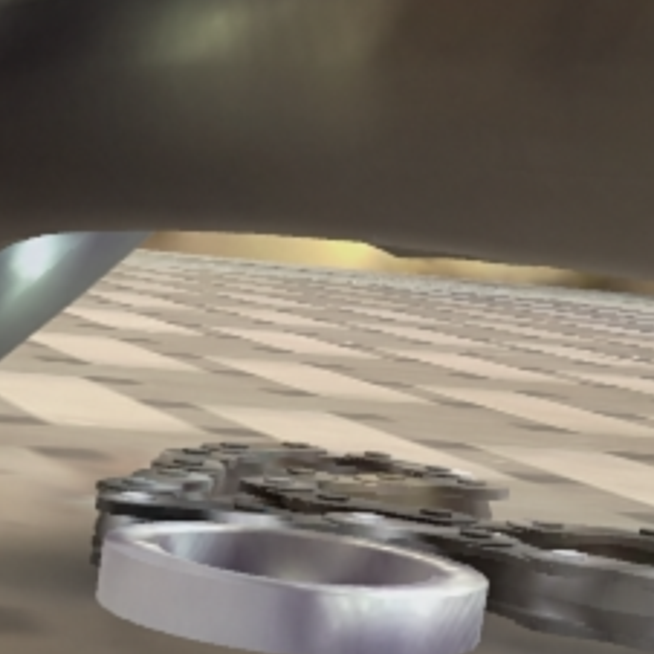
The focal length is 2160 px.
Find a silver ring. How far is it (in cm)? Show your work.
Pixel: (146, 585)
Endpoints: (98, 569), (483, 614)
Size in pixels = sqrt((483 - 98)**2 + (614 - 569)**2) = 388 px
Real size ~ 3.7 cm
Distance = focal length * real size / size in pixels = 2160 * 3.7 / 388 = 20.6 cm
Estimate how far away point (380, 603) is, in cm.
19.4
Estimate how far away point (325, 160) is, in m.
0.154
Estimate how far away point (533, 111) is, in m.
0.132
